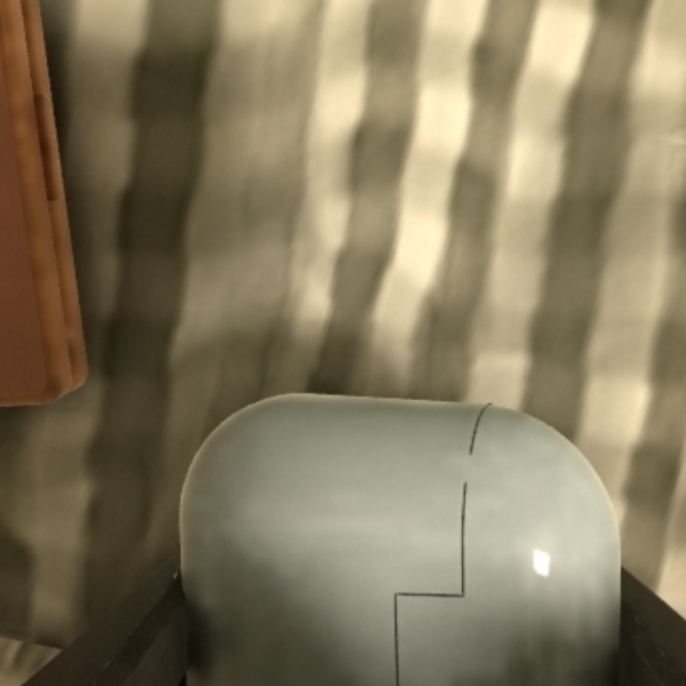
Query: How much distance lies between the surface at (153, 158) and the surface at (357, 238), point to point? Use centimeters.
Result: 3.6 centimeters
Query: How much distance lies between the surface at (556, 509) and the surface at (347, 477), point to point? Use centimeters.
Result: 2.1 centimeters
Query: How much distance lies between the surface at (86, 251) and the surface at (340, 0), point to point? Use centimeters.
Result: 5.7 centimeters
Query: farther from camera: the surface at (556, 509) than the surface at (86, 251)?
Result: no
Query: quick q: the surface at (357, 238) under 20 centimeters from the cam?
Result: yes
Query: Estimate the distance from the camera to the surface at (347, 477). Use centimeters.
Result: 7.3 centimeters
Query: I want to know how far the surface at (153, 158) is from the camera. Use centimeters.
Result: 10.8 centimeters
